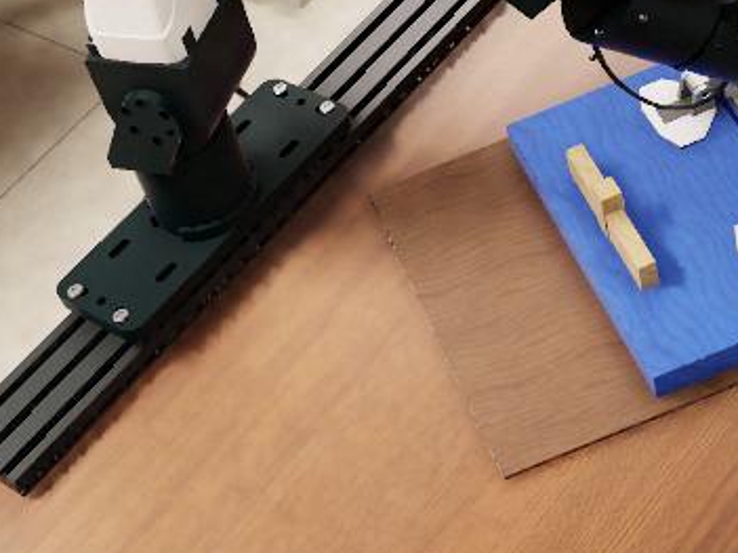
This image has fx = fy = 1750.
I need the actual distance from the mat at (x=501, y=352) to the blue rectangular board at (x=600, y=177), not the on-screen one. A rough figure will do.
11 centimeters
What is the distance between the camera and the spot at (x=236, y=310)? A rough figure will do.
101 centimeters
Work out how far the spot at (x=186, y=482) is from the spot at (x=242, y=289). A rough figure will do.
14 centimeters
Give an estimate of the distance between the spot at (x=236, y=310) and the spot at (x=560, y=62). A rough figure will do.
26 centimeters
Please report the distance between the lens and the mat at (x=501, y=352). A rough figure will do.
94 centimeters
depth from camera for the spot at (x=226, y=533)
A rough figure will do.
91 centimeters
